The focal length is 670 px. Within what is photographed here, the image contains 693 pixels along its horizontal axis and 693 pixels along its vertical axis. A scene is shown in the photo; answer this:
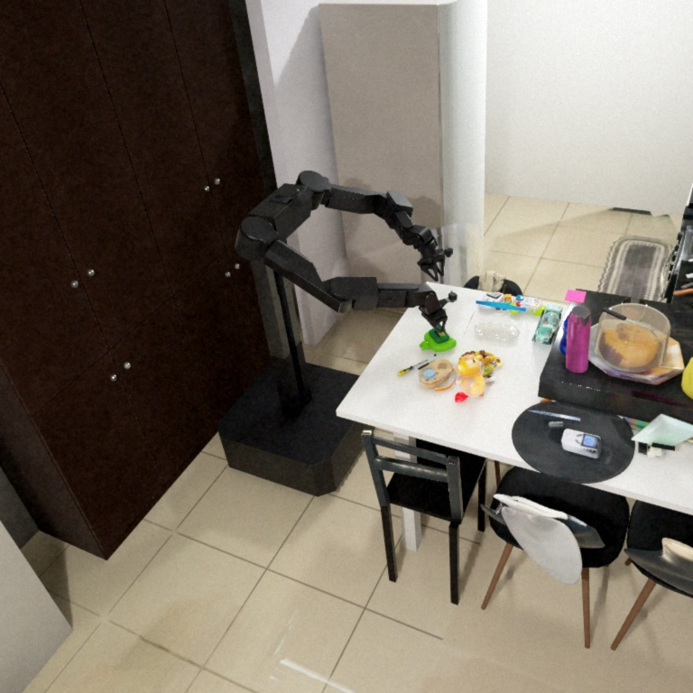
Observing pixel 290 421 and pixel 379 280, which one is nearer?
pixel 290 421

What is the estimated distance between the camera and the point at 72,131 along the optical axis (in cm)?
227.2

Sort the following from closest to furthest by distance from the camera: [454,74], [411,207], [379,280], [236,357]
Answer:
1. [411,207]
2. [454,74]
3. [236,357]
4. [379,280]

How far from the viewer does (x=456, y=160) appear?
11.218 feet

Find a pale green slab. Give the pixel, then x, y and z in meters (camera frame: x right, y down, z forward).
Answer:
(673, 429), at (0.949, 0.240, 1.948)

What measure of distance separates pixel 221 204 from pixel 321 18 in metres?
1.025

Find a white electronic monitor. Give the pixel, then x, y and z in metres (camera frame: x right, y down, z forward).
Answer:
(592, 442), at (0.748, 0.292, 2.041)

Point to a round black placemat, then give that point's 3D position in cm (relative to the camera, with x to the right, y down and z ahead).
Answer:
[610, 429], at (83.2, 26.0, 211.5)

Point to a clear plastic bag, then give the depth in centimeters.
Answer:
(508, 321), 253.6 centimeters

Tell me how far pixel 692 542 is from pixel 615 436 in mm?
446

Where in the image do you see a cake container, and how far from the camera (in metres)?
(630, 346), 2.118 metres

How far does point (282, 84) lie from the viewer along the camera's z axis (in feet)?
10.164

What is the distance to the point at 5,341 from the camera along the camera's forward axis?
2205 millimetres

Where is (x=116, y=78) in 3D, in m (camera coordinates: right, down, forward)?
(-0.819, -0.955, 2.394)

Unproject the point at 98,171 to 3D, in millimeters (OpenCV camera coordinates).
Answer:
(-888, -626, 2406)

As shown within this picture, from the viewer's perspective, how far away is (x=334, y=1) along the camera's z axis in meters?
3.174

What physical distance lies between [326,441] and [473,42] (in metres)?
2.015

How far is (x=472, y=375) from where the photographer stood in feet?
7.244

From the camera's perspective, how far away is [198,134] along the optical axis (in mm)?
2842

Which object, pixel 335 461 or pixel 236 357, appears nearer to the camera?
pixel 335 461

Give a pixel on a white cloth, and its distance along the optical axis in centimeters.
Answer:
[540,545], 191.3 centimeters

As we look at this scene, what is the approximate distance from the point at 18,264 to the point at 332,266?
6.606 feet

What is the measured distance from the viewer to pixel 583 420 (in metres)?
2.158
